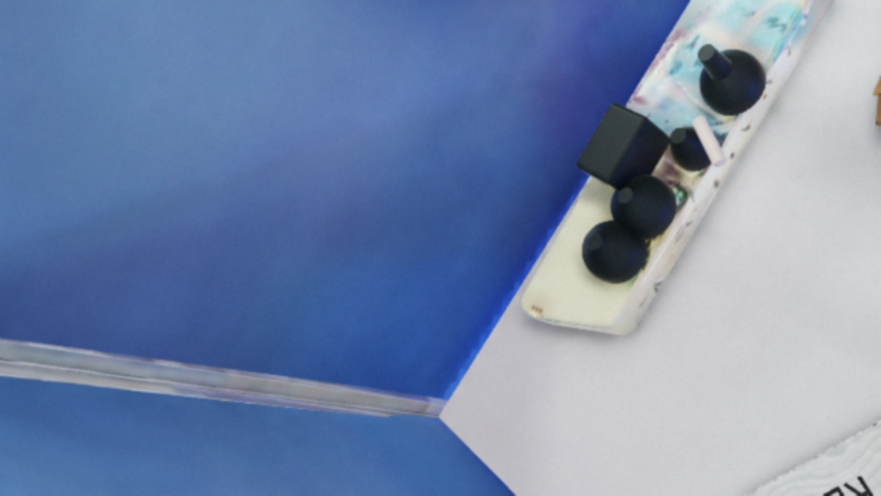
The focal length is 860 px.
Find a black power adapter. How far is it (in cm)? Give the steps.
Pixel: (617, 148)
Edges: (586, 146), (674, 216)
Size in pixels = √((674 - 586)² + (216 - 146)²) = 112 px
Real size ≈ 7.1 cm
Distance from the camera = focal length · real size / size in pixels = 860 · 7.1 / 112 = 54.5 cm
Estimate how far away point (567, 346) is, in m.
0.61
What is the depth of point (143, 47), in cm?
38.7
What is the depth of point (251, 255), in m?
0.49
